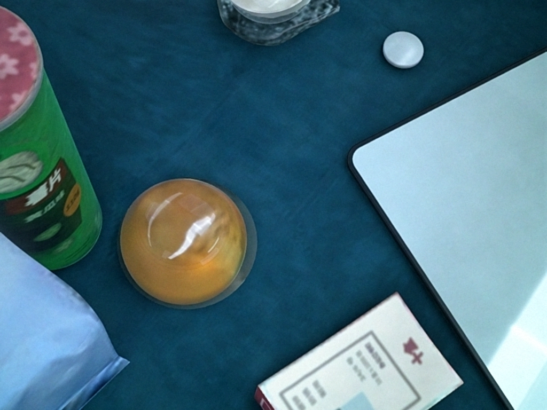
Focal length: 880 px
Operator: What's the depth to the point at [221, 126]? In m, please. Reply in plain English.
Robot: The depth is 0.623 m.
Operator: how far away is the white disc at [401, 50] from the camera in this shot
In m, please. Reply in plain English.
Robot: I'd say 0.640 m.
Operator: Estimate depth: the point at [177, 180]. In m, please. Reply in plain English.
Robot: 0.561 m.
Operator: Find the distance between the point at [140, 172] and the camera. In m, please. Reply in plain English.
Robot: It's 0.606 m away.
